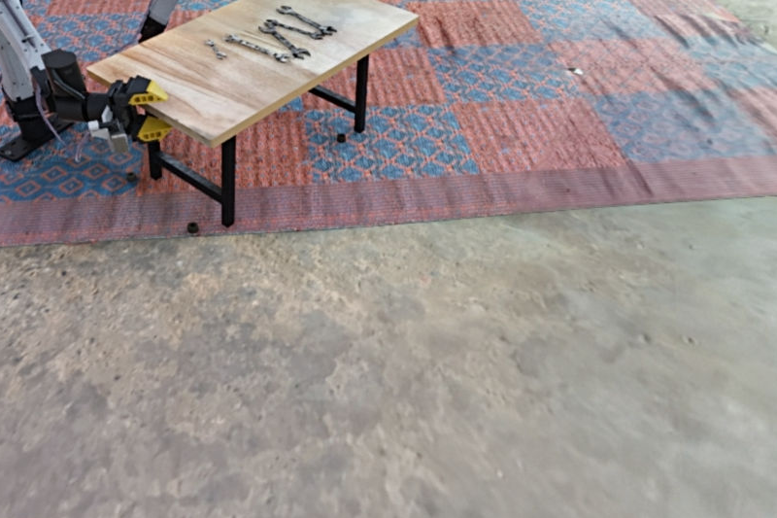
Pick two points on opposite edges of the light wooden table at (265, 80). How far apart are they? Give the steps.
Actual span ≈ 65.6 cm
Edge pixels: (148, 153), (389, 4)
Span in pixels = sqrt((389 - 148)^2 + (153 - 4)^2) = 283 px
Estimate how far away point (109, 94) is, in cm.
108.1
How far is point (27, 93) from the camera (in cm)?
140.7
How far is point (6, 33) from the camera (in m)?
1.167
